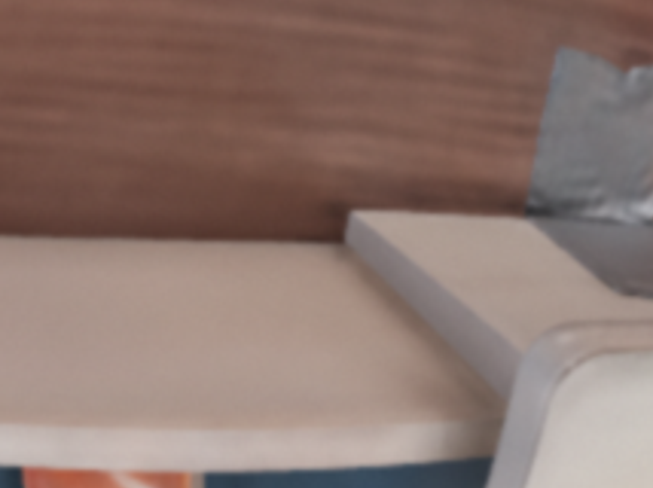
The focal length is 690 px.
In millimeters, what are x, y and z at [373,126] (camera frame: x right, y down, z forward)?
(11, -27, 157)

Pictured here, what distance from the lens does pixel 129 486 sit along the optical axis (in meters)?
0.10

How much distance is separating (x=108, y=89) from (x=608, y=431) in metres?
0.12

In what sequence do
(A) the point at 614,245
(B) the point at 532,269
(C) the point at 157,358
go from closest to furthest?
1. (C) the point at 157,358
2. (B) the point at 532,269
3. (A) the point at 614,245

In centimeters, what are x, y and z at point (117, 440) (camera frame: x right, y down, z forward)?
(-2.2, 2.2, 7.1)

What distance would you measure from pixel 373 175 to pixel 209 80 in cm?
4.4

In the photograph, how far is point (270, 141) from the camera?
0.15 m

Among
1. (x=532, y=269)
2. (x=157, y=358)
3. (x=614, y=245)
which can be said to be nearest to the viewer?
(x=157, y=358)

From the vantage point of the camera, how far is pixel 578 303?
10.5 centimetres

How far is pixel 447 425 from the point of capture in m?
0.08

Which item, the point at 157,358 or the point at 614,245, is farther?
the point at 614,245

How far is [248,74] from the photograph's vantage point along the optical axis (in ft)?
0.48

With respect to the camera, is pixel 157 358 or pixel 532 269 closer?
pixel 157 358

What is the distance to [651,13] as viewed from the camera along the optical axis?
17.0 cm

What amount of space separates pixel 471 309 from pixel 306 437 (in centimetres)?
3.4

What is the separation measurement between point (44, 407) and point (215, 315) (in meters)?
0.04

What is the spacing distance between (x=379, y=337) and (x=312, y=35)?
0.07 metres

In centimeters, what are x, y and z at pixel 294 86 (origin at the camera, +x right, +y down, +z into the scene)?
(-0.6, -3.5, 15.0)

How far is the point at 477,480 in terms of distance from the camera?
0.361 feet

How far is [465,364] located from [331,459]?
0.03m

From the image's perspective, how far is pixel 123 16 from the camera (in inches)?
5.40

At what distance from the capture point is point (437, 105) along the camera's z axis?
16.0 centimetres
